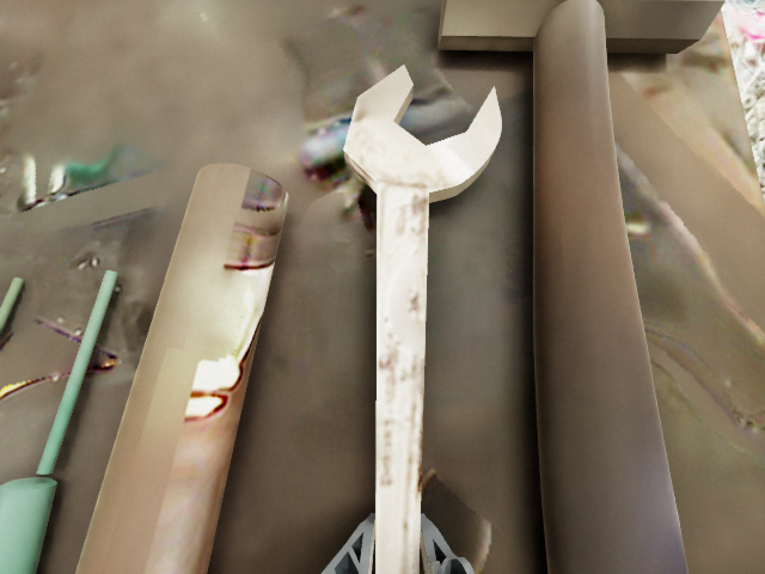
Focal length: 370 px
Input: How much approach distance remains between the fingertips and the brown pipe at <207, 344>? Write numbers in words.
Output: Ten millimetres.
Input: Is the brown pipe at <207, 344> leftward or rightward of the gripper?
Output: Left.
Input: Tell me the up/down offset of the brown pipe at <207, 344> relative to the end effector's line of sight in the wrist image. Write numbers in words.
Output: Up: fifty millimetres.
